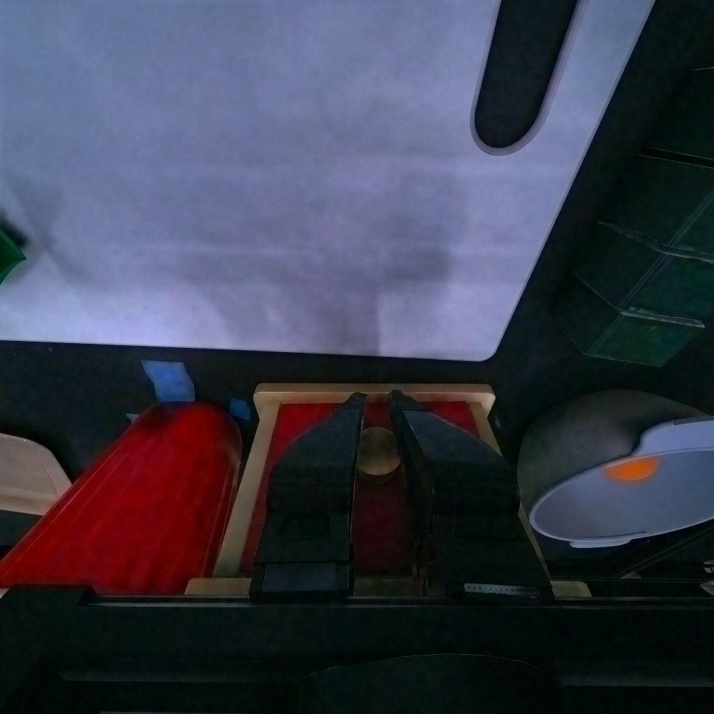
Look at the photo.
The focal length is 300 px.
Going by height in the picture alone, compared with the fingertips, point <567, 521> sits lower.
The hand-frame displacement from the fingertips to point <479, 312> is 0.05 m to the right, 0.04 m up and 0.02 m forward.
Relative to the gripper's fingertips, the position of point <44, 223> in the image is higher.
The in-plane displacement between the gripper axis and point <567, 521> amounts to 0.14 m to the right and 0.12 m down.
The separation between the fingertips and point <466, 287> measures 0.07 m.
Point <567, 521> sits 0.22 m from the camera.
